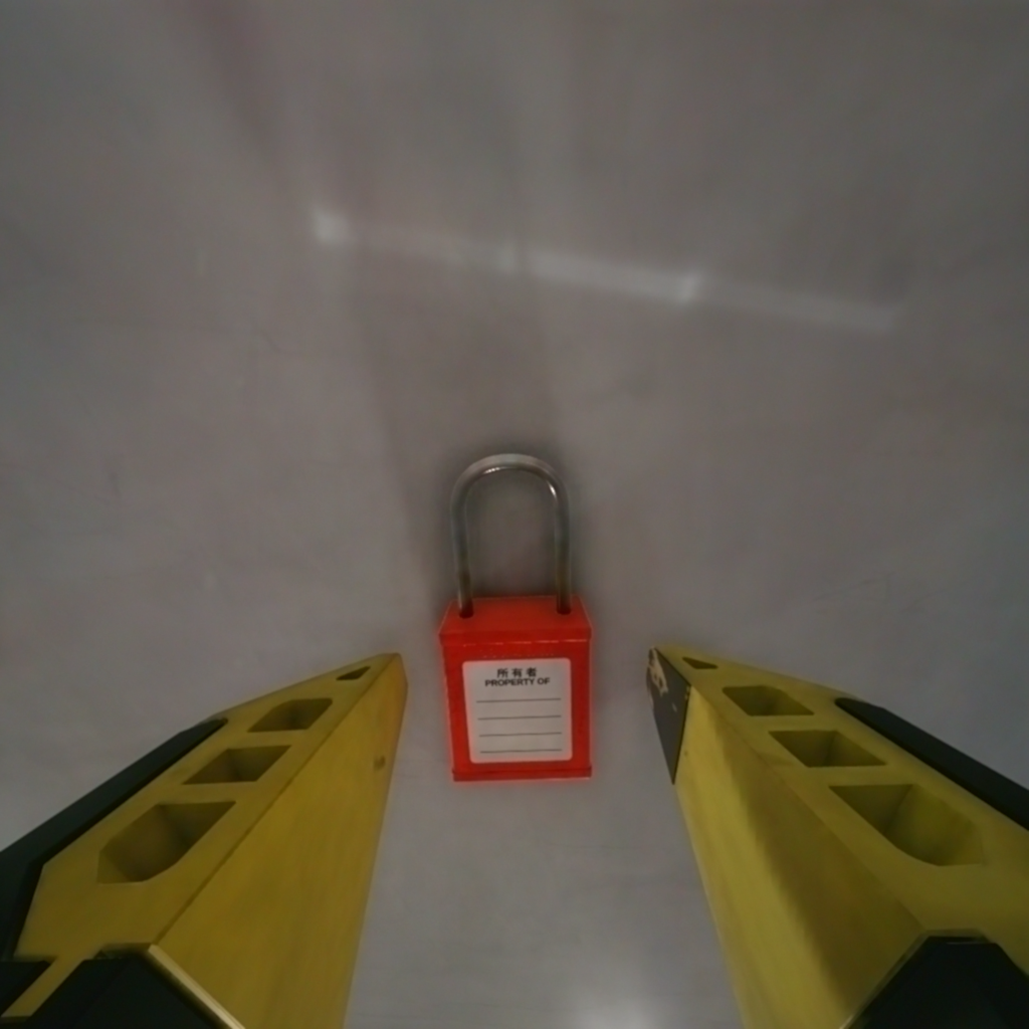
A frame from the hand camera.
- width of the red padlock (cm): 3.8
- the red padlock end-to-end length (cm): 8.7
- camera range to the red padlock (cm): 9.6
